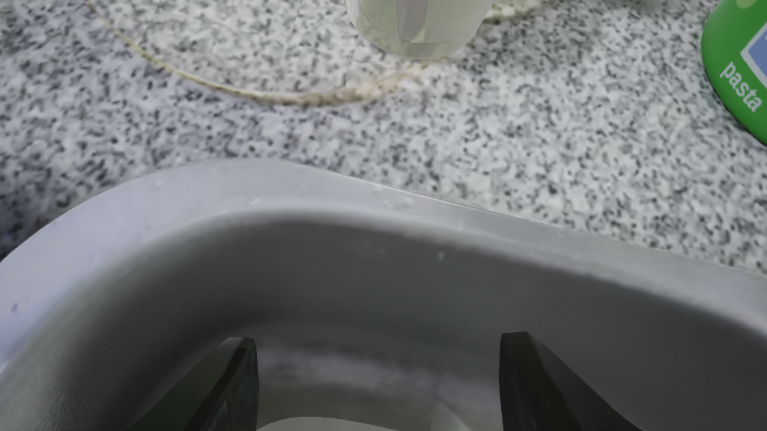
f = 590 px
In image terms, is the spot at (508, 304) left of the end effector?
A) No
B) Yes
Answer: A) No
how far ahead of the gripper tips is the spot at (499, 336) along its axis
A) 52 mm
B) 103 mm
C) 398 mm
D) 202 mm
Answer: D) 202 mm
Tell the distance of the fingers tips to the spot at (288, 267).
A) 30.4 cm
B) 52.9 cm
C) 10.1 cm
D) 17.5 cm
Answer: D) 17.5 cm
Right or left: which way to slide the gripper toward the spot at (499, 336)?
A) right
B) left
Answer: A) right
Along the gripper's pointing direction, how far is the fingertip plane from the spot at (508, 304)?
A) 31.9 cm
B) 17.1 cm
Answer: B) 17.1 cm
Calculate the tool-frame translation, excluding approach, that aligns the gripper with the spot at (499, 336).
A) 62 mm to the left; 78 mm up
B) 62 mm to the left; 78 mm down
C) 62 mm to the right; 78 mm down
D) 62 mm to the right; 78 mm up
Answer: C) 62 mm to the right; 78 mm down
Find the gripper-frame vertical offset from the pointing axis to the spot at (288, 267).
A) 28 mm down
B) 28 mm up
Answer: A) 28 mm down
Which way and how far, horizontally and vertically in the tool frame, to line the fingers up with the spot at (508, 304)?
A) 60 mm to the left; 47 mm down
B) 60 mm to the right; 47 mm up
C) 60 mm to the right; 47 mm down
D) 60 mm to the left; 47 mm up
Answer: C) 60 mm to the right; 47 mm down
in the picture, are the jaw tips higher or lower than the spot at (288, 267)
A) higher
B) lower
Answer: B) lower
